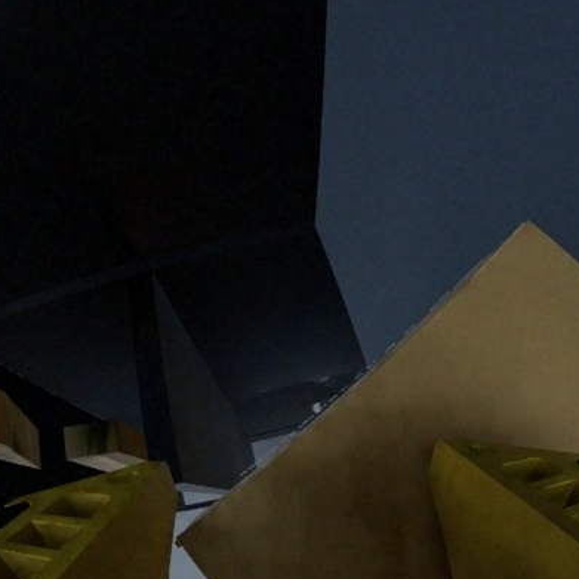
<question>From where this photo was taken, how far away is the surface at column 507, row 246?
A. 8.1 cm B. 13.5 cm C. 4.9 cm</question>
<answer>B</answer>
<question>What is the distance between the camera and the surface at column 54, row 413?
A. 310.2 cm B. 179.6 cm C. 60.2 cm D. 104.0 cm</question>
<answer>D</answer>
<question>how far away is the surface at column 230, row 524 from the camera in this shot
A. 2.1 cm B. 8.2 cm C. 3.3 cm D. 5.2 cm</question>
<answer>B</answer>
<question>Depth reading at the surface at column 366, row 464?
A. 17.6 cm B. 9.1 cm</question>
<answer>B</answer>
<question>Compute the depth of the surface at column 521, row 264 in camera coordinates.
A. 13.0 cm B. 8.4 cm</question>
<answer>A</answer>
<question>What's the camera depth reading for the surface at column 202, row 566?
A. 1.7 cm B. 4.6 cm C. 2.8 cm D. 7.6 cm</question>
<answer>D</answer>
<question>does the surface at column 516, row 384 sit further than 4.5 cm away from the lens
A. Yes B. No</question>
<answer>A</answer>
